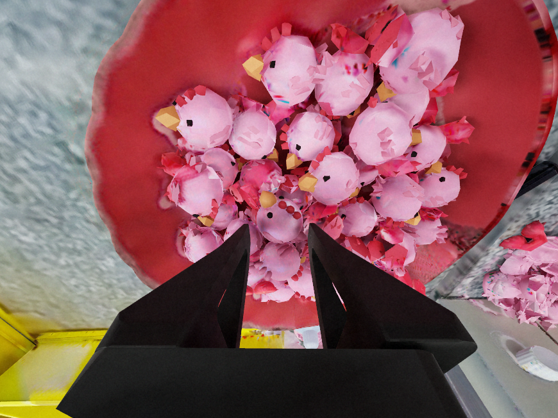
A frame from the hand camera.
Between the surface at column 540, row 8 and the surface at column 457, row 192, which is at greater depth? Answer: surface at column 457, row 192
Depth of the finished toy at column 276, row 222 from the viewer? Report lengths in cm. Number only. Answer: 11.2
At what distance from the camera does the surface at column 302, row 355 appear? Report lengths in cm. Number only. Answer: 3.8
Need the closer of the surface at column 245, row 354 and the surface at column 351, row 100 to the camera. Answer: surface at column 245, row 354
